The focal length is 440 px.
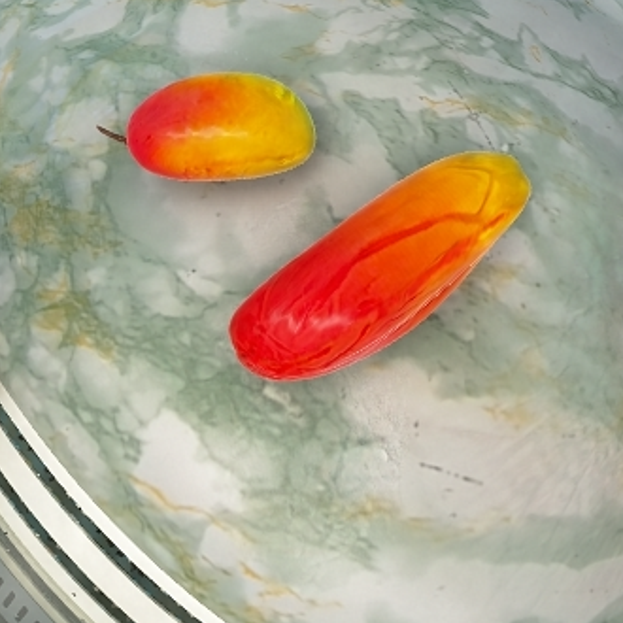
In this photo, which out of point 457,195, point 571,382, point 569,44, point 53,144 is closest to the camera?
point 457,195

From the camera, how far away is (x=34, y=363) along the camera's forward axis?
0.19 metres

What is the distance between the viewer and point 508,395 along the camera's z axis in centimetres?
16.6

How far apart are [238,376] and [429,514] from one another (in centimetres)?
9.7

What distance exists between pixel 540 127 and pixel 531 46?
0.179 feet

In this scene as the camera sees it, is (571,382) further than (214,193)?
No

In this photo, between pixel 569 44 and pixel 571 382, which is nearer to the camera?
pixel 571 382

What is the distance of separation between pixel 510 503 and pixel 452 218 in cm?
11.9

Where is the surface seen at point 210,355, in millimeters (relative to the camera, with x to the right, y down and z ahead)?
(-42, 19, 183)

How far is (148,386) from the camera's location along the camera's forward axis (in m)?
0.18

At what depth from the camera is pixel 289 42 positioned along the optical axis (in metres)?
0.20

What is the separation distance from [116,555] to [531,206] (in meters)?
0.26

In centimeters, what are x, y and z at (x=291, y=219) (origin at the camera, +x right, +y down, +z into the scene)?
(-0.9, -3.9, 18.7)

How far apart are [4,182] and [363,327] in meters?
0.23

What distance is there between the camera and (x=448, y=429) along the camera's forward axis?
6.58 inches

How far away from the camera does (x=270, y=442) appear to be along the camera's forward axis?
0.17m

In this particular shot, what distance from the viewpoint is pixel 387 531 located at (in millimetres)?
164

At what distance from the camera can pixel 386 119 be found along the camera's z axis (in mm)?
189

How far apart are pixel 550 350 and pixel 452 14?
0.18 metres

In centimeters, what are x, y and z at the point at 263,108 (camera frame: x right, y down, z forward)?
(-1.9, -7.6, 15.4)

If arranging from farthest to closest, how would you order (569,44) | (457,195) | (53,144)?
1. (53,144)
2. (569,44)
3. (457,195)

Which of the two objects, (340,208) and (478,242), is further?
(340,208)

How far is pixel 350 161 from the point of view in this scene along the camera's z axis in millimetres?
188
